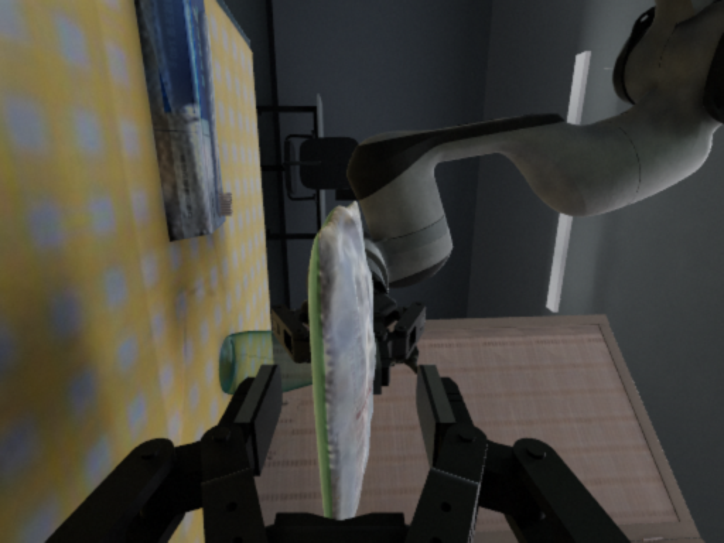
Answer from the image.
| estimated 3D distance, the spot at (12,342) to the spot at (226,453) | 0.17 metres |
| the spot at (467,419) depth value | 0.13 metres |
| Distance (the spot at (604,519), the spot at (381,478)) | 0.90 metres |
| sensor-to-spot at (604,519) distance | 0.09 metres |
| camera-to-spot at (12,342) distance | 0.20 metres |
